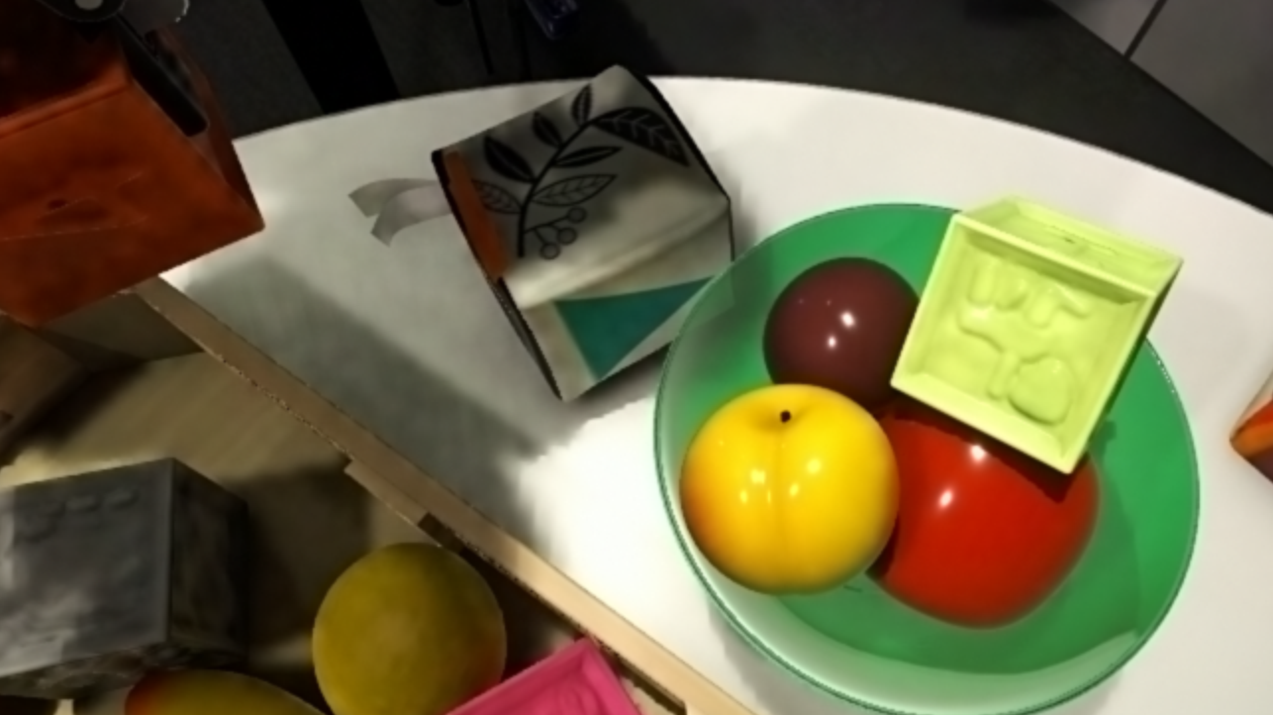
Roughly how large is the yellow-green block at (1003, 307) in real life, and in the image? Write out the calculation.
Real size ~ 5.5 cm
Edge pixels: (930, 272), (1130, 369)
Apparent size = sqrt((1130 - 930)**2 + (369 - 272)**2) = 222 px
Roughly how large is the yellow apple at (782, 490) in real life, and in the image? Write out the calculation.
Real size ~ 6.0 cm
Edge pixels: (679, 490), (900, 490)
Apparent size = 900 - 679 = 221 px
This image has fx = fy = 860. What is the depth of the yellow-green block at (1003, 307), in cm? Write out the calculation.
Depth = focal length * real size / apparent size = 860 * 5.5 / 222 = 21.3 cm
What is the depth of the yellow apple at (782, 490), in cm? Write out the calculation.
Depth = focal length * real size / apparent size = 860 * 6.0 / 221 = 23.3 cm
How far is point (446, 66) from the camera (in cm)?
135.8
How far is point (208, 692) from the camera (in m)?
0.255
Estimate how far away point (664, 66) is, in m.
1.372
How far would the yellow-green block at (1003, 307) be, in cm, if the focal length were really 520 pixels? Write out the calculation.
Depth = focal length * real size / apparent size = 520 * 5.5 / 222 = 12.9 cm
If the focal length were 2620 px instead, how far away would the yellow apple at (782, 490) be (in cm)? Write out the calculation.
Depth = focal length * real size / apparent size = 2620 * 6.0 / 221 = 71.1 cm
